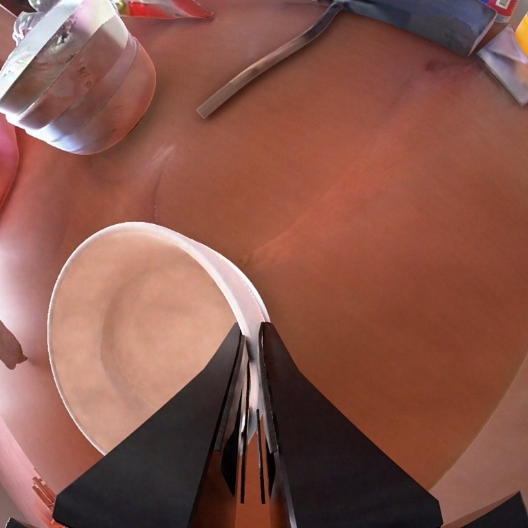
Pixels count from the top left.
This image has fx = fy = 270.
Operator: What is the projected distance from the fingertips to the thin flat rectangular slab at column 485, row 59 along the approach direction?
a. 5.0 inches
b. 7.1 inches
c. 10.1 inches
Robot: a.
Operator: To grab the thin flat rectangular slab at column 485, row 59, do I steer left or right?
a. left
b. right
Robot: b.
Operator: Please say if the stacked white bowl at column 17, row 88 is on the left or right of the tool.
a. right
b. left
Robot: b.
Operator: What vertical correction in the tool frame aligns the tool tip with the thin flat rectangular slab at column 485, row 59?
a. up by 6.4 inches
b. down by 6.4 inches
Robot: a.
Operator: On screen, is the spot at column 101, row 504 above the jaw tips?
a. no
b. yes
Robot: a.
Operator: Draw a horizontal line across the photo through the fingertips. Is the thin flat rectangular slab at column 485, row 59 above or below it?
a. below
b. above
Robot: b.
